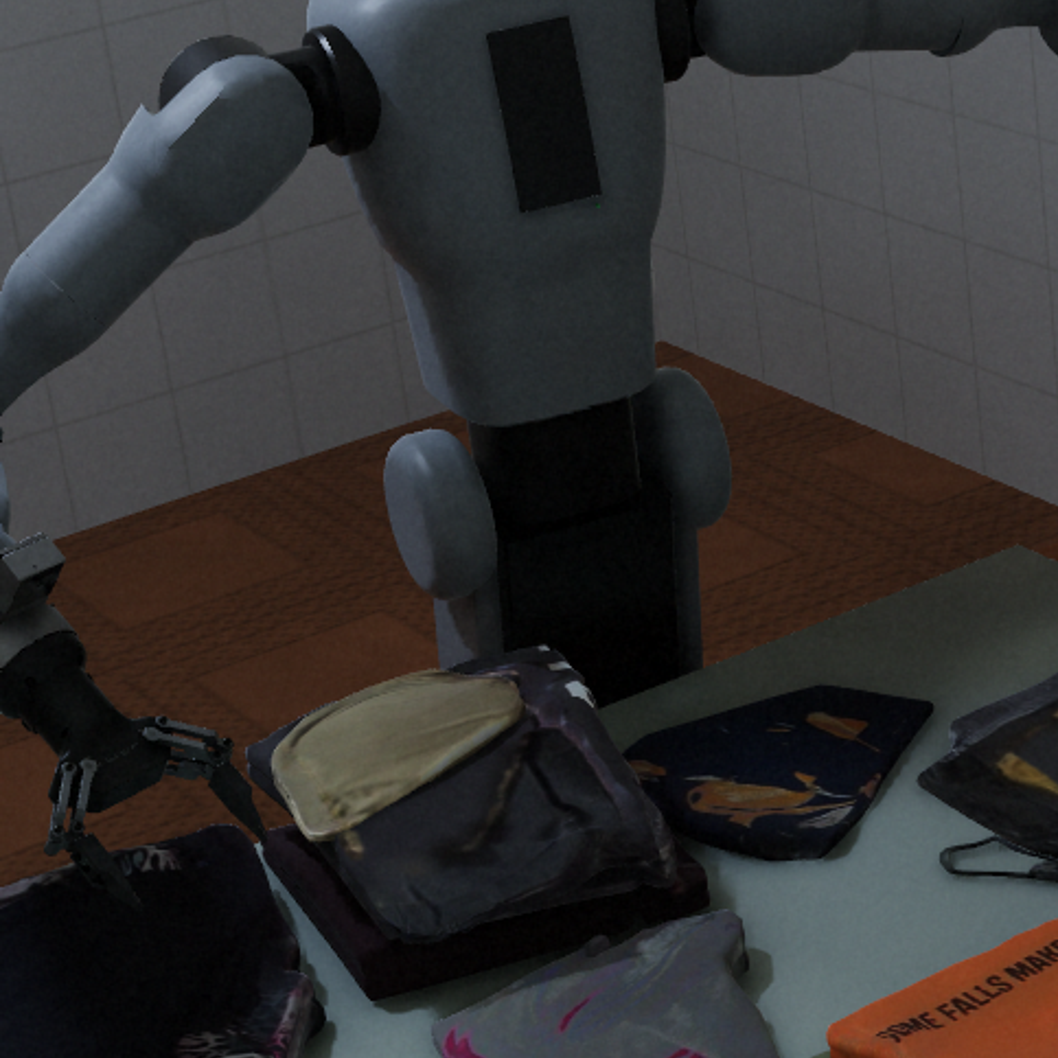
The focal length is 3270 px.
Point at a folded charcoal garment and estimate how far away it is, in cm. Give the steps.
Pixel: (526, 802)
Edge pixels: (324, 851), (610, 740)
Span in pixels = √((610 − 324)² + (851 − 740)²) = 307 px
Real span ≈ 22.4 cm
Distance = focal length × real span ÷ span in pixels = 3270 × 22.4 ÷ 307 = 238.6 cm
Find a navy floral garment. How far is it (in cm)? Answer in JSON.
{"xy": [763, 752], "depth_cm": 258.8}
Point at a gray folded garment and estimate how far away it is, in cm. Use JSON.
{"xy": [669, 1030], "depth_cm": 221.8}
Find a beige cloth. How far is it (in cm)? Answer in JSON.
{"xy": [434, 728], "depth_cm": 243.2}
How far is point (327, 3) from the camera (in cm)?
258.5
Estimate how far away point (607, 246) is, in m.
2.63
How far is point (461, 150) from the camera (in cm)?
255.4
